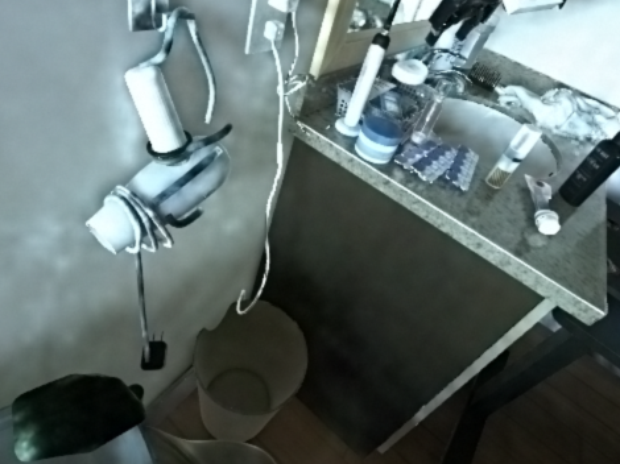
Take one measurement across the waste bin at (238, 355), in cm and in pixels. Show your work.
Actual span ≈ 27.0 cm
Opposite edges: (203, 328), (282, 407)
Span in the image = √((282 − 203)² + (407 − 328)²) = 112 px
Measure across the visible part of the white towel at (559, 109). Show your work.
Actual span ≈ 11.3 cm
Opposite edges: (553, 127), (568, 89)
Span in the image = √((568 − 553)² + (127 − 89)²) = 41 px
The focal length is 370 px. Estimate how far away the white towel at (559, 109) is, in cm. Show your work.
Depth = focal length × actual span ÷ span in the image = 370 × 11.3 ÷ 41 = 102.0 cm
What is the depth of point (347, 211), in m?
0.738
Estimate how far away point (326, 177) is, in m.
0.735
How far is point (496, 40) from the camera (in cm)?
122.7
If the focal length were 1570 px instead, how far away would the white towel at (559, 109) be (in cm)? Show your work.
Depth = focal length × actual span ÷ span in the image = 1570 × 11.3 ÷ 41 = 432.7 cm
